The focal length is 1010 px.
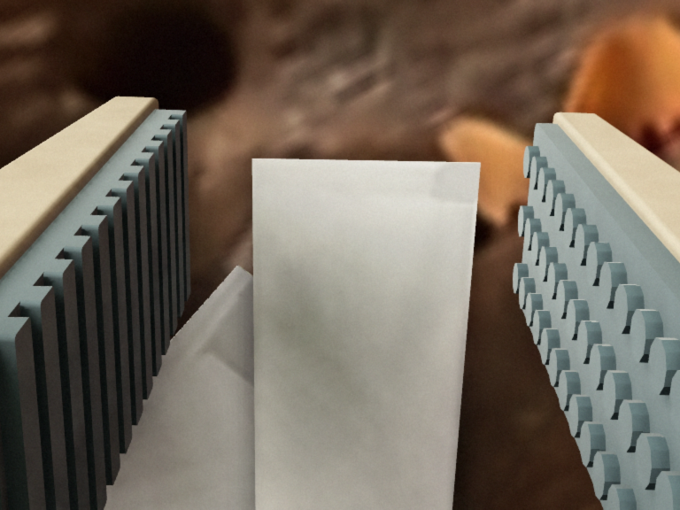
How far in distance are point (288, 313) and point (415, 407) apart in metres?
0.019

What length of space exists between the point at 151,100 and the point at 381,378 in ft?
0.134

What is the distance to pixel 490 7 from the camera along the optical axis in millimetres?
109

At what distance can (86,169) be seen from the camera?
0.074m

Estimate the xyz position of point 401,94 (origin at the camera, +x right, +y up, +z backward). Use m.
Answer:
(0.007, 0.018, -0.112)

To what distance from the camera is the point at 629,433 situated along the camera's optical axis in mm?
60

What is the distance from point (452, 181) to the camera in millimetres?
107

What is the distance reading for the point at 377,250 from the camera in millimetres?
110

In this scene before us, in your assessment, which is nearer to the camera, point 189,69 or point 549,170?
point 549,170

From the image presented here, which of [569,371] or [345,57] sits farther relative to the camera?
[345,57]

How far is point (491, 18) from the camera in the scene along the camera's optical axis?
0.109m

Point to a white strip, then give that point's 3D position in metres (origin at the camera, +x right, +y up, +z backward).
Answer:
(384, 322), at (0.005, -0.008, -0.113)

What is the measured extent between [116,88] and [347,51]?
2.6 cm

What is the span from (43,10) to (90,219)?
53 millimetres

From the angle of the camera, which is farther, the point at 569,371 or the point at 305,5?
the point at 305,5

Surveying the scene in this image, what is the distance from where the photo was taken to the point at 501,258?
0.118 meters

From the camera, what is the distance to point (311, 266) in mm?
111

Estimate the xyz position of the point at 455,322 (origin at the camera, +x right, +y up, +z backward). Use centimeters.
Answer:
(1.3, -0.8, -11.3)
